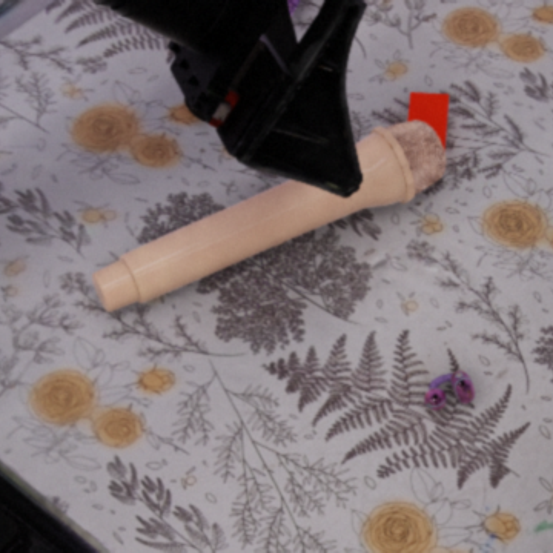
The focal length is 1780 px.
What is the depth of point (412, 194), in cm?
111.2
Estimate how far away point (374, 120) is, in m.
1.185
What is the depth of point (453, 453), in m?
1.014
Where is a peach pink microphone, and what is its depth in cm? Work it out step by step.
Pixel: (241, 228)
Endpoints: (106, 308), (440, 140)
Size in the image = sqrt((440 - 106)**2 + (308 - 140)**2) = 374 px
True size ~ 23.3 cm
Depth = focal length * true size / size in the image = 1780 * 23.3 / 374 = 110.9 cm
